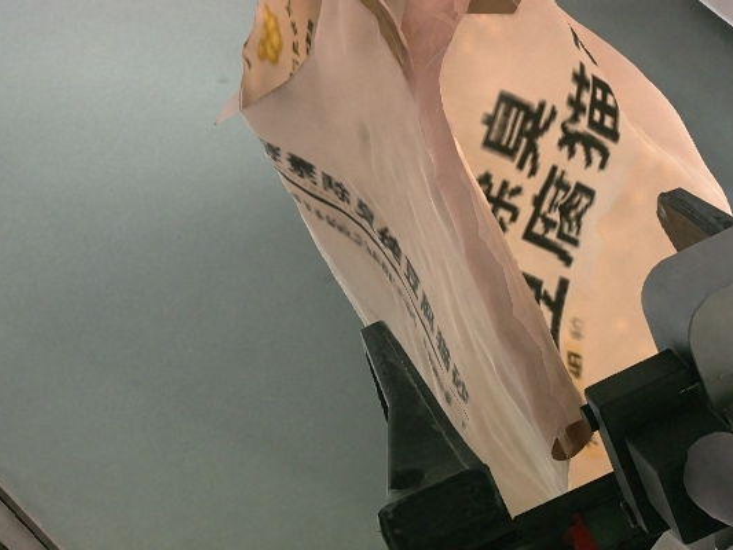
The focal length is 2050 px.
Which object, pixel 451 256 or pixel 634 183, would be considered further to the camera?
pixel 634 183

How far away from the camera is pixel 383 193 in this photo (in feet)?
1.90

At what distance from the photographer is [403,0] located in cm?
57.8

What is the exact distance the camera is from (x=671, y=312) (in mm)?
302

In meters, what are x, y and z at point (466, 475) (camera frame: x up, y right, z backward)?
(-0.034, 0.017, -0.350)

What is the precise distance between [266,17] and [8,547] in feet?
0.83

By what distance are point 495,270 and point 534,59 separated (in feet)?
0.42

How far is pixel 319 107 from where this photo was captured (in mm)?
585

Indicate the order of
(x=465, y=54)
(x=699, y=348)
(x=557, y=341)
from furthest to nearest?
(x=557, y=341) → (x=465, y=54) → (x=699, y=348)

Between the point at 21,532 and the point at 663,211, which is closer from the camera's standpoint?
the point at 663,211

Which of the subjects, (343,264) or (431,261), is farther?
(343,264)

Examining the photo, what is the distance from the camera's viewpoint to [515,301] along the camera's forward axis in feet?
1.58

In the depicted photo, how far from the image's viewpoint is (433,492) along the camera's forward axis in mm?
350

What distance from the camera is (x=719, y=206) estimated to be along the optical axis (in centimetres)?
70.0

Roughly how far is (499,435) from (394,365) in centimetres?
12.1

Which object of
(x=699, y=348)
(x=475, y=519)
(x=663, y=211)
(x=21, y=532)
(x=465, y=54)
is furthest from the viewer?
(x=21, y=532)

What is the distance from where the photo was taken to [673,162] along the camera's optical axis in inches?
26.27

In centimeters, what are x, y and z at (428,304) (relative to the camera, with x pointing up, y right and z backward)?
(-0.8, 1.8, -58.1)

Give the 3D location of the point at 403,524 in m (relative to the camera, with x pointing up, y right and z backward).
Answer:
(-0.042, 0.006, -0.348)

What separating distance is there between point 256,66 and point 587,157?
10.5 centimetres

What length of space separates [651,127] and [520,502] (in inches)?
7.03

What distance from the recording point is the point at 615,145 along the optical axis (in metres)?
0.63

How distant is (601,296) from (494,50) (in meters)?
0.10
